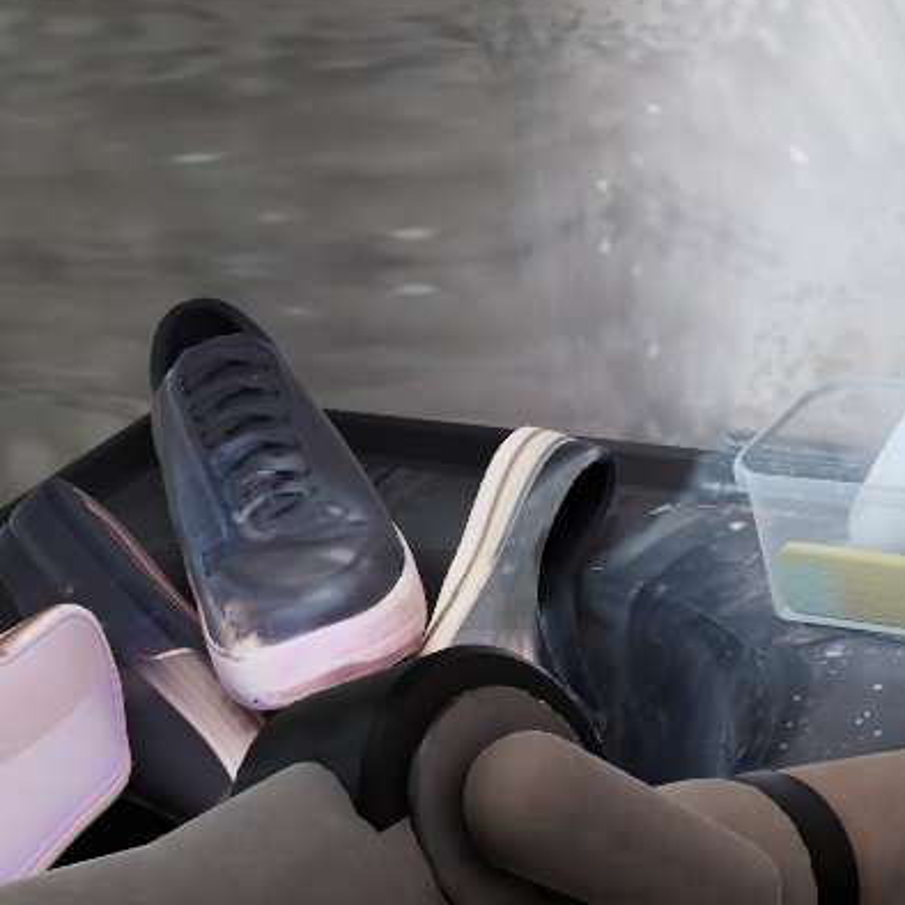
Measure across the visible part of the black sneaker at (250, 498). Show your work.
Actual span ~ 8.6 cm
Edges: (174, 524), (358, 463)
Span in pixels = sqrt((358 - 174)**2 + (524 - 463)**2) = 194 px
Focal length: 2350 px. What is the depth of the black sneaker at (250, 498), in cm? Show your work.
Distance from the camera = focal length * actual span / span in pixels = 2350 * 8.6 / 194 = 104.2 cm
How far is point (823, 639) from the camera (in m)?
0.987
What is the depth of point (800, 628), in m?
0.999
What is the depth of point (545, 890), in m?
0.600
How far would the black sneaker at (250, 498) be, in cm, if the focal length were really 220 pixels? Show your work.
Distance from the camera = focal length * actual span / span in pixels = 220 * 8.6 / 194 = 9.8 cm
